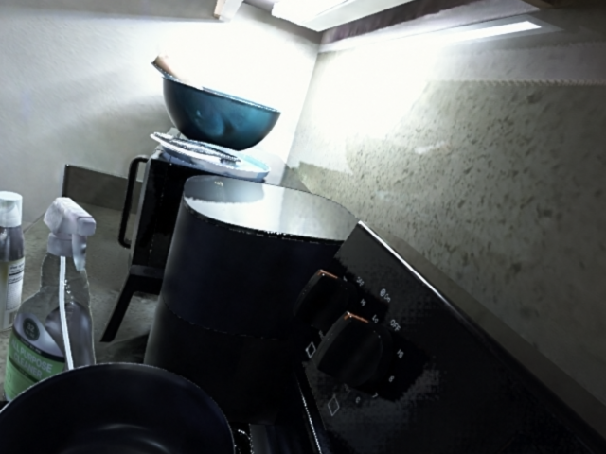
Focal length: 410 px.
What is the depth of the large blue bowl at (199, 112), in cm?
93.3
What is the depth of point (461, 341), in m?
0.254
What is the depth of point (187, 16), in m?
1.093
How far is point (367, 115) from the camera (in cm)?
75.1
